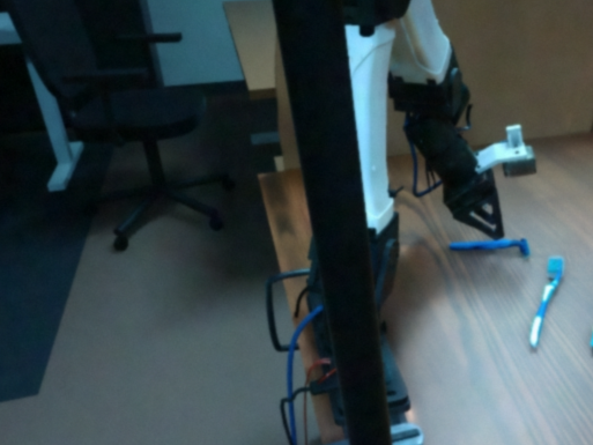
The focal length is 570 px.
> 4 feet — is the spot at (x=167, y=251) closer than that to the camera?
No.
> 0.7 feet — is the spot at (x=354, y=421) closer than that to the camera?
No.
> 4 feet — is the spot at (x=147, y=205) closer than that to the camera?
No.
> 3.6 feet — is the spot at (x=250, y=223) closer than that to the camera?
No.
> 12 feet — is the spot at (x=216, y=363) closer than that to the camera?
Yes.
